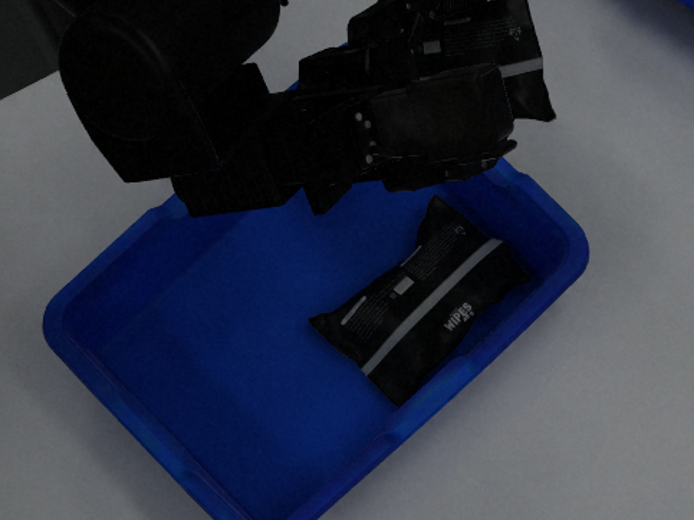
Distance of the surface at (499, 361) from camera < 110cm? no
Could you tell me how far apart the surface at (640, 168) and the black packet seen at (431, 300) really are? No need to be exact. 20cm
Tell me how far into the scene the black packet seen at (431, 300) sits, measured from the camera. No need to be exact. 162cm
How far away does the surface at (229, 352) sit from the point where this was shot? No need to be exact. 165cm
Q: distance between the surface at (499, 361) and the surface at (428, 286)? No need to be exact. 8cm
